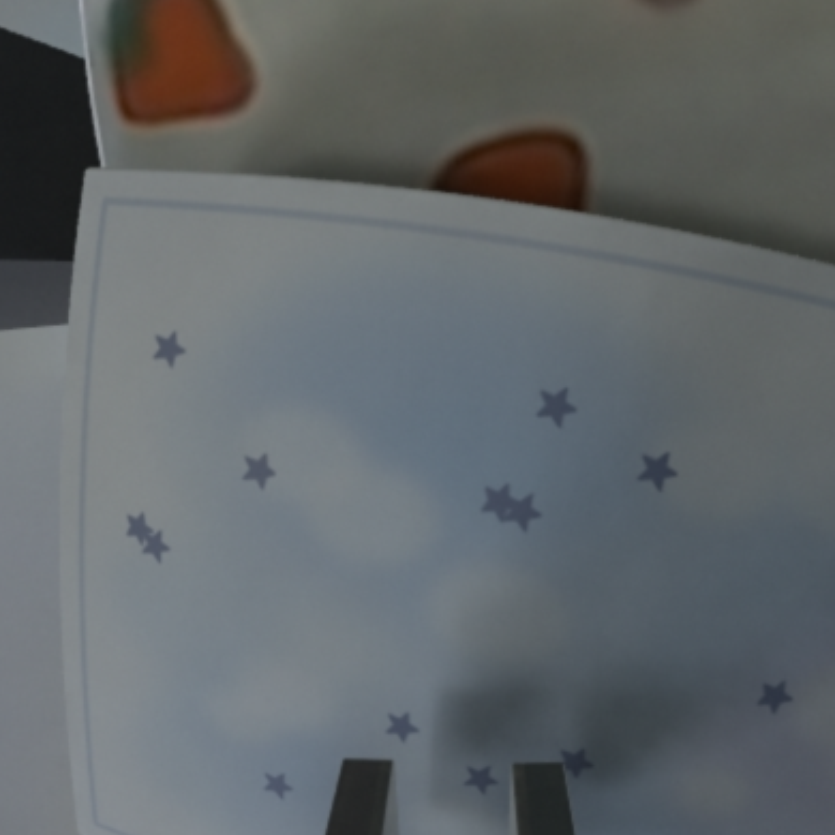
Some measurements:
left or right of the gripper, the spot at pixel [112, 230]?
left
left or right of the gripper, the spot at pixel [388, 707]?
left
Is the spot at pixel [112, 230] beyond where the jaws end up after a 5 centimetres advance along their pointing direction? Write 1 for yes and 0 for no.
0
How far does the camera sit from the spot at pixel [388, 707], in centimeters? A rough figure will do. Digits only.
12
